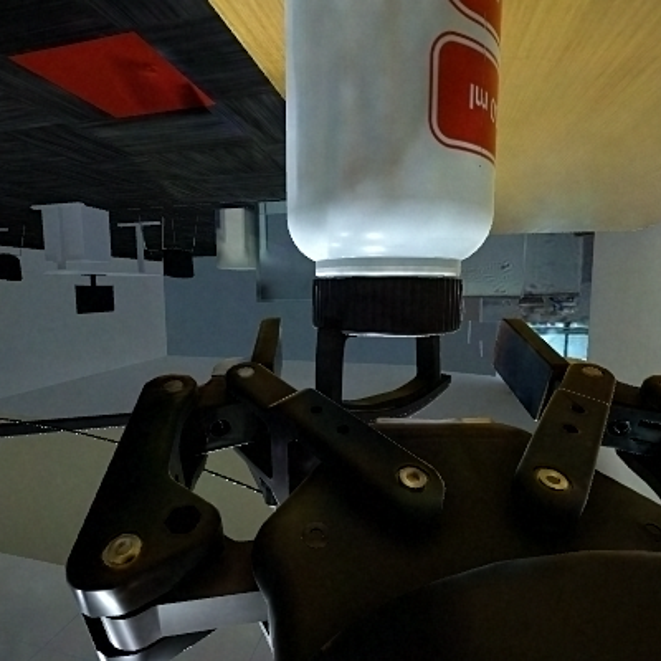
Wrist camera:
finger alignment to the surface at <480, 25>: Right 3.0 centimeters, up 10.7 centimeters.
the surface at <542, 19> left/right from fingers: Right 16.3 centimeters.
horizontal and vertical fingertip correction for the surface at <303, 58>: Left 3.3 centimeters, up 9.8 centimeters.
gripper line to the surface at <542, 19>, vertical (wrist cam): Up 15.4 centimeters.
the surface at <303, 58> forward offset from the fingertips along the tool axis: 2.8 centimeters.
